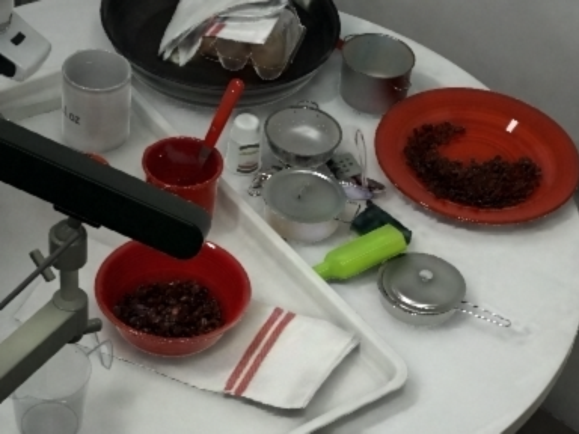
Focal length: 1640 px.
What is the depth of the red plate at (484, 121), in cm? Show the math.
Real span: about 25.9 cm
Opposite edges: (375, 130), (578, 181)
Apparent span = sqrt((578 - 375)^2 + (181 - 130)^2) = 209 px
Depth = focal length * real span / apparent span = 1640 * 25.9 / 209 = 203.2 cm
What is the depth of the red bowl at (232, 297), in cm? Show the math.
Real span: about 16.2 cm
Opposite edges: (95, 298), (249, 298)
Apparent span = 249 - 95 = 154 px
Depth = focal length * real span / apparent span = 1640 * 16.2 / 154 = 172.5 cm
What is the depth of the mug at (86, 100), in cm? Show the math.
Real span: about 8.0 cm
Opposite edges: (62, 100), (131, 100)
Apparent span = 131 - 62 = 69 px
Depth = focal length * real span / apparent span = 1640 * 8.0 / 69 = 190.1 cm
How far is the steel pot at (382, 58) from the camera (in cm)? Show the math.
Real span: about 8.8 cm
Opposite edges: (340, 70), (409, 76)
Apparent span = sqrt((409 - 340)^2 + (76 - 70)^2) = 69 px
Depth = focal length * real span / apparent span = 1640 * 8.8 / 69 = 209.2 cm
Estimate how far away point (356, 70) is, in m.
2.152
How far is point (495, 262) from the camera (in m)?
1.932
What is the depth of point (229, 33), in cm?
206.0
